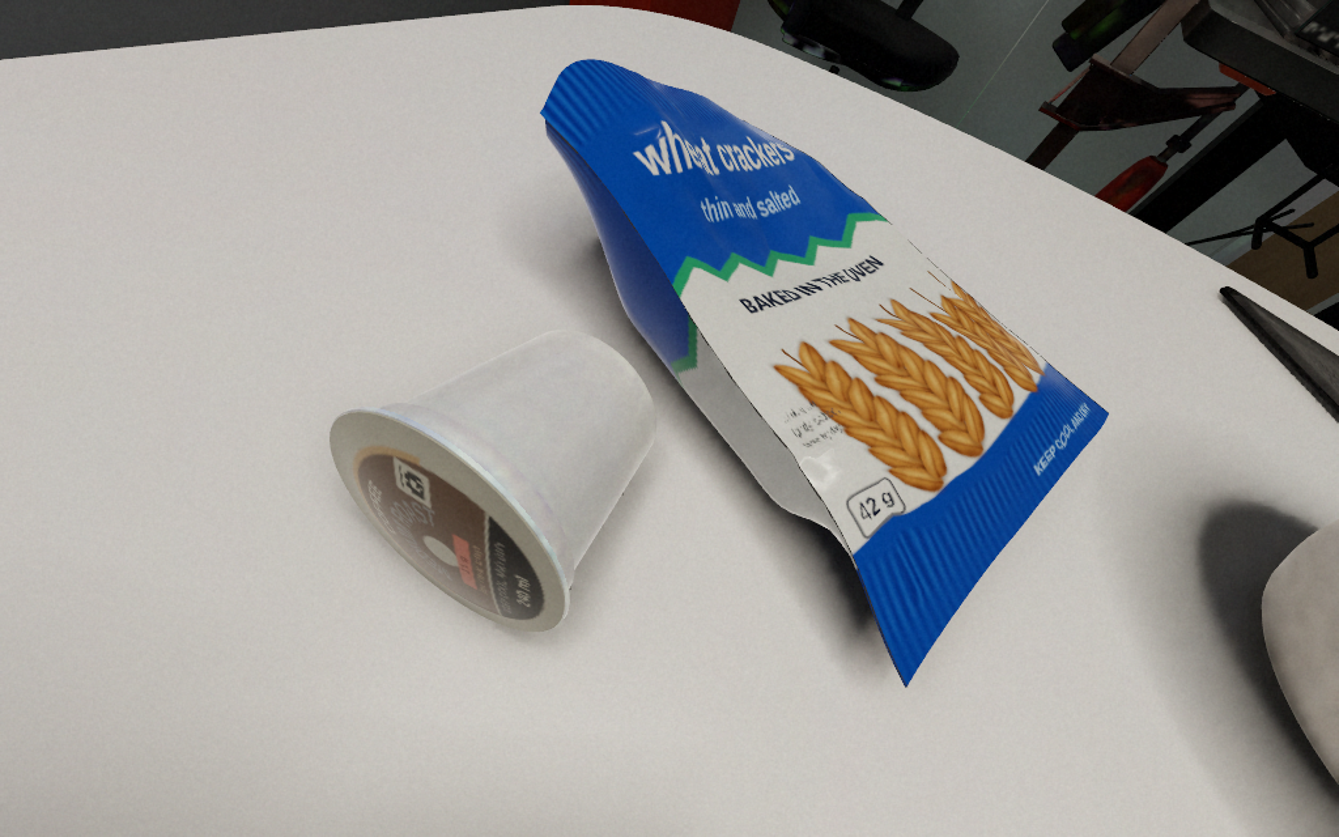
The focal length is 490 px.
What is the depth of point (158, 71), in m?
0.17
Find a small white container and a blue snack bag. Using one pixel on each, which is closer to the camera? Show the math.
Small white container: pixel (545, 445), depth ≈ 7.9 cm
Blue snack bag: pixel (921, 409), depth ≈ 12.3 cm
Compare the depths: 7.9 < 12.3
Closer: small white container
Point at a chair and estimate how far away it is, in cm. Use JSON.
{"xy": [900, 67], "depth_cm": 138.0}
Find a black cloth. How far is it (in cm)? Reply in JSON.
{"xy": [1291, 343], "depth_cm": 27.4}
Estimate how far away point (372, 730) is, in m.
0.09
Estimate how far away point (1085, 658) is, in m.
0.14
